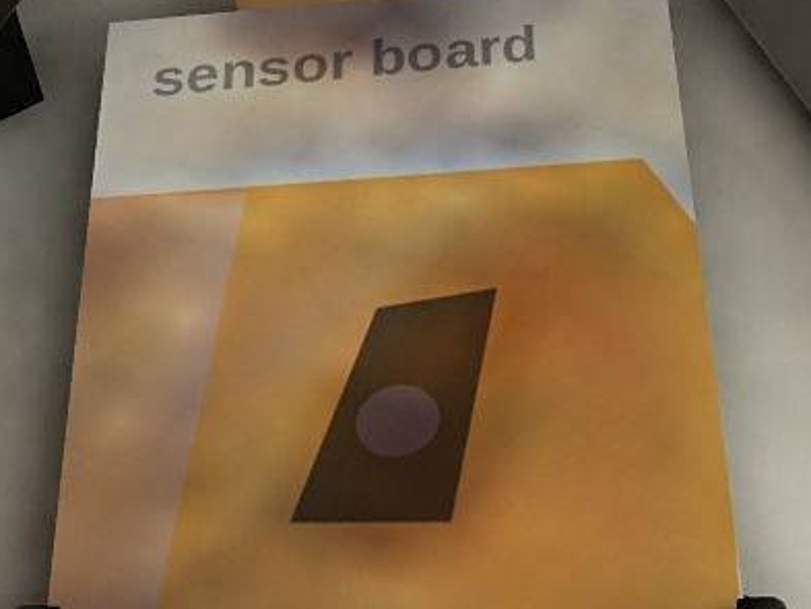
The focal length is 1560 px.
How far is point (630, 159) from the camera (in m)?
0.22
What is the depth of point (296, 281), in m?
0.21
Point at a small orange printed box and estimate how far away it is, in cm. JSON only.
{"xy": [391, 471], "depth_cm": 19.5}
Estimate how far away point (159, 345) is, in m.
0.20
